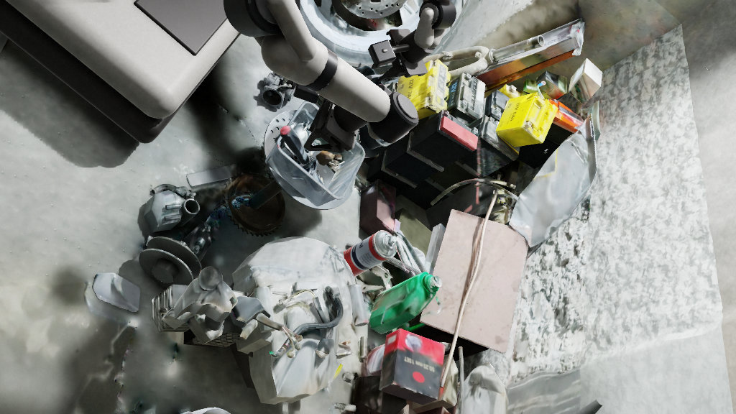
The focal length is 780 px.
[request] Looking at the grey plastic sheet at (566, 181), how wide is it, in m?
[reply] Looks like 0.13 m.
